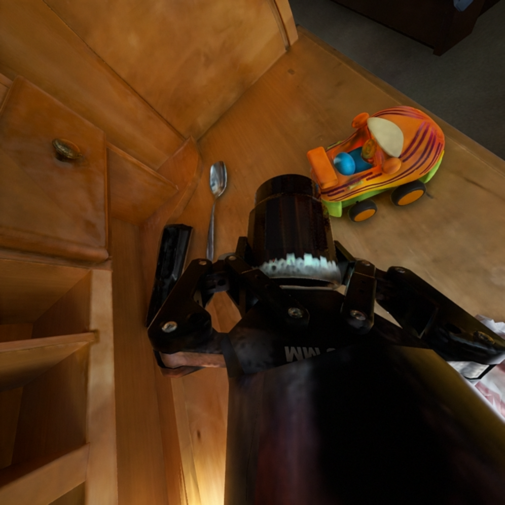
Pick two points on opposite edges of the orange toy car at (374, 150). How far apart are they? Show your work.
Real span ≈ 9.7 cm
Edges: (361, 113), (395, 205)
Apparent span = sqrt((395 - 361)^2 + (205 - 113)^2) = 98 px
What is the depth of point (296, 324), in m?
0.070
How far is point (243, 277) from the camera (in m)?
0.097
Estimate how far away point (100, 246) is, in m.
0.172
